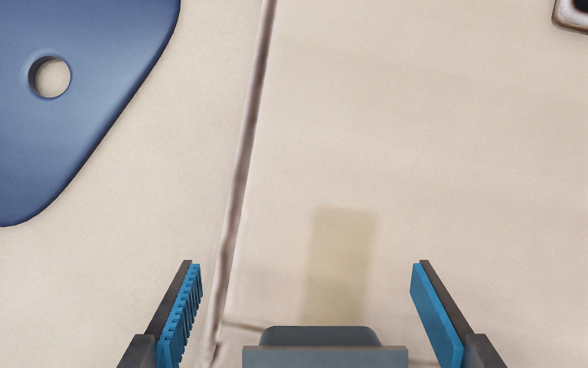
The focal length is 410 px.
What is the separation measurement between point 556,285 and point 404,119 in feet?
0.52

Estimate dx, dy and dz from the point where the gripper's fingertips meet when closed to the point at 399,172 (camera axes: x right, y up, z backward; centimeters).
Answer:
(7.0, 4.9, -11.4)

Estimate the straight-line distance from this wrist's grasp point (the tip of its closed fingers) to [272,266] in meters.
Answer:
0.12

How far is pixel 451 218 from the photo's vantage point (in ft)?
0.95

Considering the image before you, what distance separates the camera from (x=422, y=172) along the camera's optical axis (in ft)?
0.95

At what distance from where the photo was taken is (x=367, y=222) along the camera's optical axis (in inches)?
11.42

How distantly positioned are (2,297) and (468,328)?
0.32 metres

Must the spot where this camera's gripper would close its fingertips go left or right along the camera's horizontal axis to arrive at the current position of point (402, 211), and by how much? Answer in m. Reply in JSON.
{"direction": "right", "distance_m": 0.072}

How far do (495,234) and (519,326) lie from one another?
0.215 ft

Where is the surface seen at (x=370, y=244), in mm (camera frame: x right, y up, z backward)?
(55, -43, -290)

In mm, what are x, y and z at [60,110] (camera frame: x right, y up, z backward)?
(-166, 53, -290)

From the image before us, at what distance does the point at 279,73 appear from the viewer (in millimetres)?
295

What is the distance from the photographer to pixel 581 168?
290 millimetres

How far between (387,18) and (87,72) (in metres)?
0.22

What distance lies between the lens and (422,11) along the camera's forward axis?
295 millimetres

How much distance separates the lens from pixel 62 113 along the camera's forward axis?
290 mm

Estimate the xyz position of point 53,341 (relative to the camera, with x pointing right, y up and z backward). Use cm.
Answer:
(-17.3, -11.3, -29.4)

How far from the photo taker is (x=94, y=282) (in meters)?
0.29

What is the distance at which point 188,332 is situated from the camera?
0.15 metres

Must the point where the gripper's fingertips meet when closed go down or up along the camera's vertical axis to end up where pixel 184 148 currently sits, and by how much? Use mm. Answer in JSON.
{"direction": "up", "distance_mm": 67}

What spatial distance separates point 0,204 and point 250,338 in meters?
0.20

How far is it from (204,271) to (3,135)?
172mm
